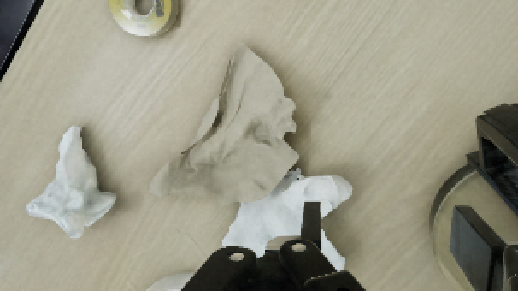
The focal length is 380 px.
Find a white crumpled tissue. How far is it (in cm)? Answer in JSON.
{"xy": [77, 194], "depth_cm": 35.1}
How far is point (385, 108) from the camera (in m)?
0.352
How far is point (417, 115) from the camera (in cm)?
35.2
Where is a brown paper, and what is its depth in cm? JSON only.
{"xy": [226, 165], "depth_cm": 35.9}
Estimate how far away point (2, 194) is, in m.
0.393
